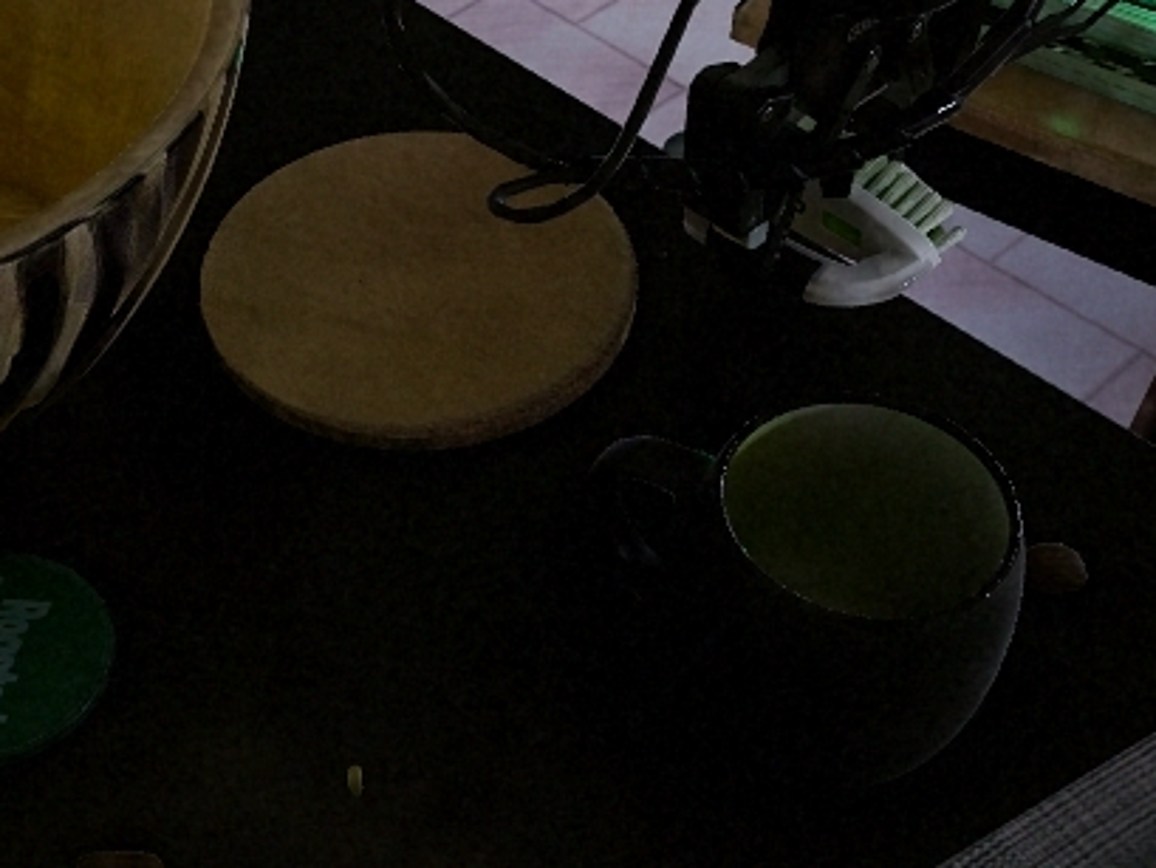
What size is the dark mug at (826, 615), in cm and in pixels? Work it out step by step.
Actual size ≈ 11.8 cm
Endpoints: (776, 404), (868, 785)
Apparent size = √((868 - 776)² + (785 - 404)²) = 392 px
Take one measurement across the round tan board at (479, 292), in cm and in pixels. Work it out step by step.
Actual size ≈ 18.1 cm
Endpoints: (197, 292), (635, 292)
Apparent size = 635 - 197 = 438 px
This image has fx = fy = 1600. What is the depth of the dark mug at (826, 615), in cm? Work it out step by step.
Depth = focal length · actual size / apparent size = 1600 · 11.8 / 392 = 48.2 cm
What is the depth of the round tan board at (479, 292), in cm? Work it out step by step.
Depth = focal length · actual size / apparent size = 1600 · 18.1 / 438 = 66.1 cm
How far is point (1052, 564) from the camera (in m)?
0.566
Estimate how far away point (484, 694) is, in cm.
55.5
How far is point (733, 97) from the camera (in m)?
0.519
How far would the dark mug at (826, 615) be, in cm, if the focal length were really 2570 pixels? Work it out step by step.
Depth = focal length · actual size / apparent size = 2570 · 11.8 / 392 = 77.4 cm
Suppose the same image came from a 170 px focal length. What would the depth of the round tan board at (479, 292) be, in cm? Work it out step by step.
Depth = focal length · actual size / apparent size = 170 · 18.1 / 438 = 7.0 cm
